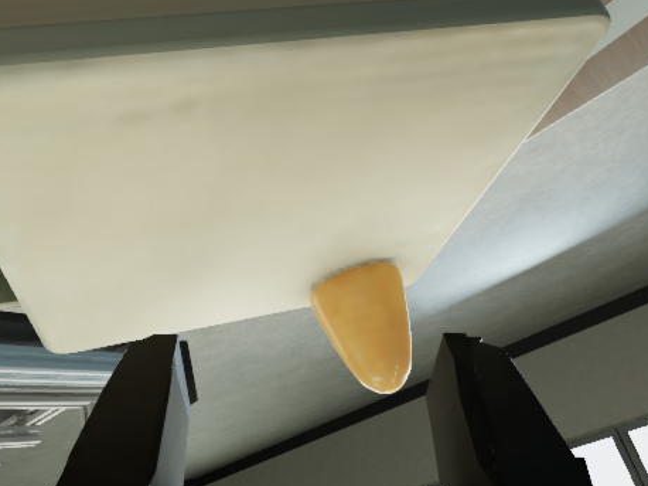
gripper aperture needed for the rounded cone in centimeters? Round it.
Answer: Close to 3 centimetres.
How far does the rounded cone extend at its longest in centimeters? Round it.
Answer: It comes to about 5 centimetres.
